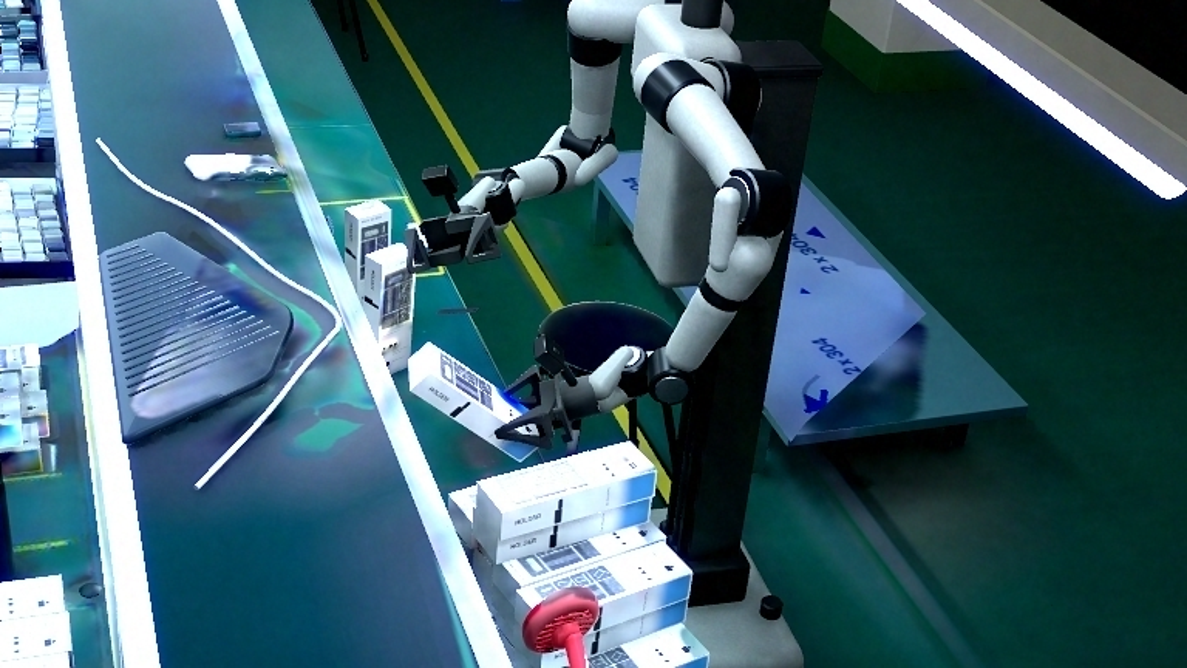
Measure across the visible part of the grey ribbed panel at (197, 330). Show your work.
True span ≈ 22.2 cm
Edge pixels: (108, 343), (293, 318)
Apparent span = √((293 - 108)² + (343 - 318)²) = 187 px
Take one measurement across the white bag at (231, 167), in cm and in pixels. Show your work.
True span ≈ 13.4 cm
Edge pixels: (188, 167), (282, 167)
Apparent span = 282 - 188 = 94 px
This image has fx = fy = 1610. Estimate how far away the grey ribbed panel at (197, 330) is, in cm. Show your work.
Depth = focal length · true span / apparent span = 1610 · 22.2 / 187 = 191.1 cm
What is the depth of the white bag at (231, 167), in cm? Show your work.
Depth = focal length · true span / apparent span = 1610 · 13.4 / 94 = 229.5 cm
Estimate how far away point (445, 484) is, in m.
2.347
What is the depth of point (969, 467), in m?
3.739
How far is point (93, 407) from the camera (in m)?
1.826
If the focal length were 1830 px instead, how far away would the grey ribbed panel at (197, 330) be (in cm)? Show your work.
Depth = focal length · true span / apparent span = 1830 · 22.2 / 187 = 217.3 cm
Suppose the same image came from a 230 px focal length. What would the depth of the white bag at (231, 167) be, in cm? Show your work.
Depth = focal length · true span / apparent span = 230 · 13.4 / 94 = 32.8 cm
